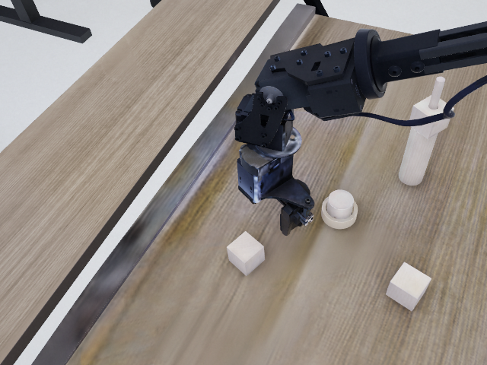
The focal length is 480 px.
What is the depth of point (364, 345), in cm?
47.6
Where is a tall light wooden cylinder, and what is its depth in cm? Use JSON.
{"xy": [418, 153], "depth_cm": 54.9}
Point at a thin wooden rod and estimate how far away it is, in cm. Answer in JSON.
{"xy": [438, 79], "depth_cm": 48.5}
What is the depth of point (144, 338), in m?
0.50
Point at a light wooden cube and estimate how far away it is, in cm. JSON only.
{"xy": [248, 255], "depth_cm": 51.5}
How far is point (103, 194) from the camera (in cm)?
44.9
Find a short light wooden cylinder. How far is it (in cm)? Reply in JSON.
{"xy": [338, 198], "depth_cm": 55.2}
